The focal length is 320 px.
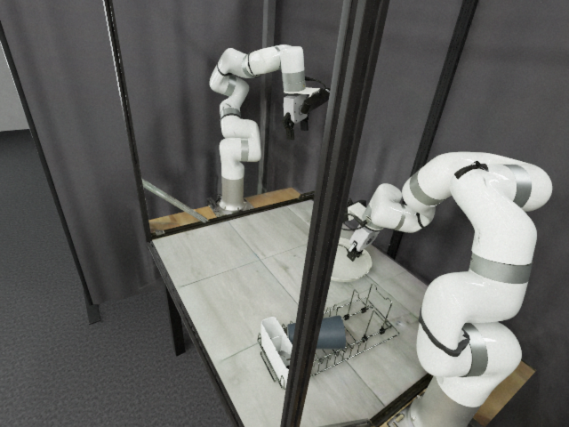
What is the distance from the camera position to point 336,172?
0.240 m

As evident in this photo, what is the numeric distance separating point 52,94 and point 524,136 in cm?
170.3

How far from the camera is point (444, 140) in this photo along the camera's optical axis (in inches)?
41.69

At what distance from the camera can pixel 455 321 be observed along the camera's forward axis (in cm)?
53.5

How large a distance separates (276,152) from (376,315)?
107.7cm

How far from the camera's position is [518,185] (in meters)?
0.554

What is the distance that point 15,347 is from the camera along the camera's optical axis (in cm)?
168.4

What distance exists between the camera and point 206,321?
0.953 metres

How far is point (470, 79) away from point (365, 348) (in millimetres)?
839

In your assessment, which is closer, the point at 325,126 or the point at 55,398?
the point at 325,126

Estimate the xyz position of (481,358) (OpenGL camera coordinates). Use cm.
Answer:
(34.1, -25.1, -55.9)

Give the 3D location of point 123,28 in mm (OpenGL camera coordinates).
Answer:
(-661, 756, -1323)

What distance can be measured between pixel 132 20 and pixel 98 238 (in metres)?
1.095

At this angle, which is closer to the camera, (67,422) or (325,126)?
(325,126)

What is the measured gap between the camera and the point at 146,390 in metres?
1.550

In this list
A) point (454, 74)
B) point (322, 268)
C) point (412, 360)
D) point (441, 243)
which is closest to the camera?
point (322, 268)

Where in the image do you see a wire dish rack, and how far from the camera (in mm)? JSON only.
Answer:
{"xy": [345, 318], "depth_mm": 987}

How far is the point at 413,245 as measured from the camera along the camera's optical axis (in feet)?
4.125
